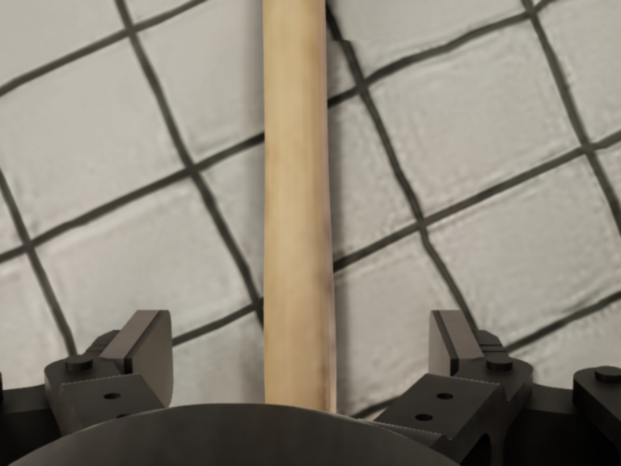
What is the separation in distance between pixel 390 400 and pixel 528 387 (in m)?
0.086

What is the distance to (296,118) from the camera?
223mm

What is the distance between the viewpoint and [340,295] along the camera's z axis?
0.241 meters

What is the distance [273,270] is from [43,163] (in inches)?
2.65

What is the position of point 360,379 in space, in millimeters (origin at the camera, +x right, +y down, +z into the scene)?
(13, 39, 242)

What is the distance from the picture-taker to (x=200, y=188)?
23.9 cm

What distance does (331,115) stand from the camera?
0.240 meters

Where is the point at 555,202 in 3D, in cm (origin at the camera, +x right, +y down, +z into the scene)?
(6.4, -0.8, 23.9)

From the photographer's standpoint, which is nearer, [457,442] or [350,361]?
[457,442]

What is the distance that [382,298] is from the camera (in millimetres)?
241

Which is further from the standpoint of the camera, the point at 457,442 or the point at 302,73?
the point at 302,73

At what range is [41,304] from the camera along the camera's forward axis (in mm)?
241

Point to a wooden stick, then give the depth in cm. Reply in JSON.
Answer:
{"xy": [313, 345], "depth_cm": 22.4}

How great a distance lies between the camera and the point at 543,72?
0.238 meters

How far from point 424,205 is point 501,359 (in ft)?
0.270

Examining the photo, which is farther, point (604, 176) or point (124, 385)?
point (604, 176)

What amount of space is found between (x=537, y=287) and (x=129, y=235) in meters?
0.107

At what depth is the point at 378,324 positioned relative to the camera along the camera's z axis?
0.241 metres
